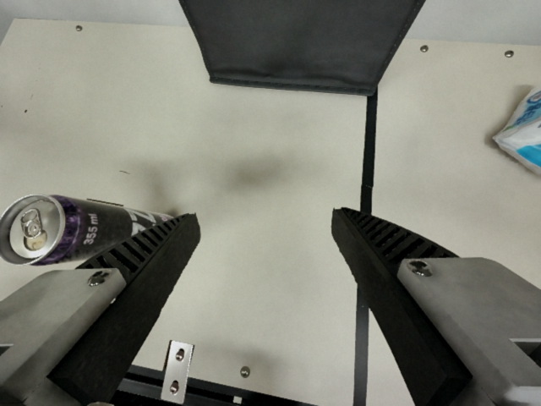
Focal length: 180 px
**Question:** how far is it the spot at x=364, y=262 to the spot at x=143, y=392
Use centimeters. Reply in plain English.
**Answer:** Roughly 37.0 centimeters.

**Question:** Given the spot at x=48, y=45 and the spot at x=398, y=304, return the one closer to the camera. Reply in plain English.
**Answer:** The spot at x=398, y=304, it seems.

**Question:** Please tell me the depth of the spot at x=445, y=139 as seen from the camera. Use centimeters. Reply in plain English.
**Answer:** The depth is 28.8 centimeters.

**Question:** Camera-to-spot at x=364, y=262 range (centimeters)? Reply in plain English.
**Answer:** It's 7.9 centimeters away.

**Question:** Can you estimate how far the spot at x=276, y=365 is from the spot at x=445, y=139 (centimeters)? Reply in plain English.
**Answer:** Roughly 42.9 centimeters in a straight line.

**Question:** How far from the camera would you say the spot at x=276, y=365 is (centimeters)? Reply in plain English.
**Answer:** It's about 24.2 centimeters away.

